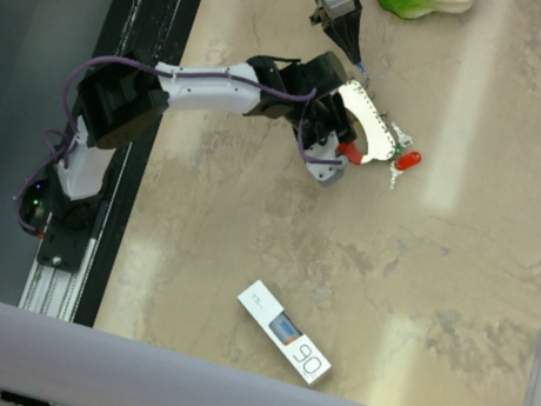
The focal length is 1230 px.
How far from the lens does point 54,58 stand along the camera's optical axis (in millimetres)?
2138

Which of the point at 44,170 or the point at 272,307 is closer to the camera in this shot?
the point at 272,307

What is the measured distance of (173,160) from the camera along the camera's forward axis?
2.08m

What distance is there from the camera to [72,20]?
7.079ft

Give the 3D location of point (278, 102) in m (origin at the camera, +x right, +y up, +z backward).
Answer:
(0.011, 0.147, -1.807)

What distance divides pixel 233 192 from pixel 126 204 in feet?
0.60

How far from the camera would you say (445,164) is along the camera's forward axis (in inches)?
80.64

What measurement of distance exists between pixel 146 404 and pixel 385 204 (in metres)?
0.65

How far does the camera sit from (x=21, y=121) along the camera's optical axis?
6.910 feet

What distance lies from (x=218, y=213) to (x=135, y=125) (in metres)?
0.40

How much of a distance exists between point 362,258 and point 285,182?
18.3cm

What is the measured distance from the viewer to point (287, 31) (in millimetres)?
2137

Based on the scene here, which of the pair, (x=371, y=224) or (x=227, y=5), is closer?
(x=371, y=224)

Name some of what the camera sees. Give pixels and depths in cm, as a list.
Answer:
- white box (309, 357): 192.1 cm
- grey keyring (374, 130): 204.8 cm

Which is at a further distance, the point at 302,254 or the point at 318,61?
the point at 302,254

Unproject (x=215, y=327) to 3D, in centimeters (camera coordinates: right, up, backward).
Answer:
(-8.9, -20.2, -198.9)

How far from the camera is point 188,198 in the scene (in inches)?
80.97

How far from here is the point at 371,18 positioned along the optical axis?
2.13 metres
